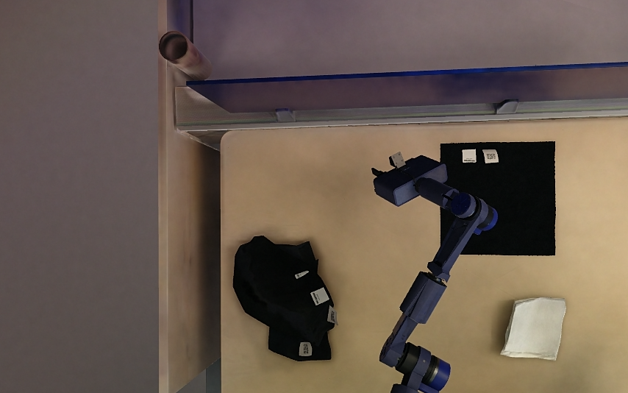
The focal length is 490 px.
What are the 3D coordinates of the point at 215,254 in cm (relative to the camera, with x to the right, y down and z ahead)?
(-34.5, 20.3, 170.9)

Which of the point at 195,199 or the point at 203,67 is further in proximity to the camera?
the point at 195,199

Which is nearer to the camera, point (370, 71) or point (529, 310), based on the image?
point (529, 310)

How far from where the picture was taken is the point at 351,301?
1.36 metres

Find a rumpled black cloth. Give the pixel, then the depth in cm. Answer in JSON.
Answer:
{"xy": [298, 344], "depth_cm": 135.7}

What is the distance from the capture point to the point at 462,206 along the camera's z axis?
96.6cm

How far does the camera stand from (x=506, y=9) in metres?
1.40

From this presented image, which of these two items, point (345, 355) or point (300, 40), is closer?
point (345, 355)

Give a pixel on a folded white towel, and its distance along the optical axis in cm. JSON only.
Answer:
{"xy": [537, 320], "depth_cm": 126.5}

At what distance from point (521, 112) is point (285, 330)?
0.86 meters

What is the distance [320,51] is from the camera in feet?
4.83

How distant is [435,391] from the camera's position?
1.01 metres

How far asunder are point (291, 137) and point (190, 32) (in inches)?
19.23

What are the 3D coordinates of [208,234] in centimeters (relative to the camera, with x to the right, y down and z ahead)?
(-35.5, 12.9, 165.2)

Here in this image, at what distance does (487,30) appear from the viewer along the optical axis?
4.608 feet

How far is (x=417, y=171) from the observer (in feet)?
3.62

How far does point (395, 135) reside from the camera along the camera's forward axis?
53.79 inches

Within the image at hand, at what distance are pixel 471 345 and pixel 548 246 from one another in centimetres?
34.2

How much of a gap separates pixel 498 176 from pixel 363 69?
0.50 m
